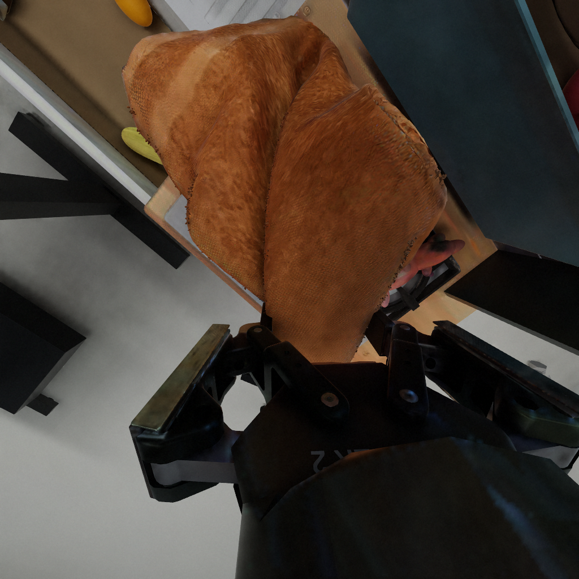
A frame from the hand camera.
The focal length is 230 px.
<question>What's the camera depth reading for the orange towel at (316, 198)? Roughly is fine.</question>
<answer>~0.10 m</answer>
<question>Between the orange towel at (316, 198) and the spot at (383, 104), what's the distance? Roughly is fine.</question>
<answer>~0.04 m</answer>
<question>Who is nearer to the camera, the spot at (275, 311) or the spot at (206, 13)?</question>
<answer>the spot at (275, 311)</answer>
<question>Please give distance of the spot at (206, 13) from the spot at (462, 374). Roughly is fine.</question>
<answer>~0.35 m</answer>
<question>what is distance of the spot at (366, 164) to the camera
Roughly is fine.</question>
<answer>~0.09 m</answer>
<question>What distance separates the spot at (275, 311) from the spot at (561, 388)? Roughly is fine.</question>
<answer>~0.12 m</answer>
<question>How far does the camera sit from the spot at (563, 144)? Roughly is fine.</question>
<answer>~0.11 m</answer>
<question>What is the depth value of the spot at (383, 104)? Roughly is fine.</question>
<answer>~0.08 m</answer>
